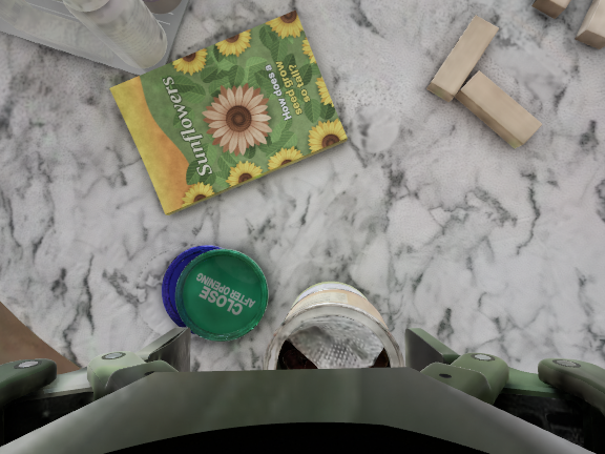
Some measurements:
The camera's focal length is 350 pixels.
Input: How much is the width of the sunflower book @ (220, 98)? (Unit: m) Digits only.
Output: 0.131
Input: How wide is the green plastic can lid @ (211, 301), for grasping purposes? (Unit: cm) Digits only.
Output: 8.7
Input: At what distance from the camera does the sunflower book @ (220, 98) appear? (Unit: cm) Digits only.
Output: 32.9
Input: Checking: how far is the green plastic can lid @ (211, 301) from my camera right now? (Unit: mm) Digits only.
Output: 326
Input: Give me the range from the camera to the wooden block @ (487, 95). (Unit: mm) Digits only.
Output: 314
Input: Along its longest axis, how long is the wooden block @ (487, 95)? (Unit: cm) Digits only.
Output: 7.5
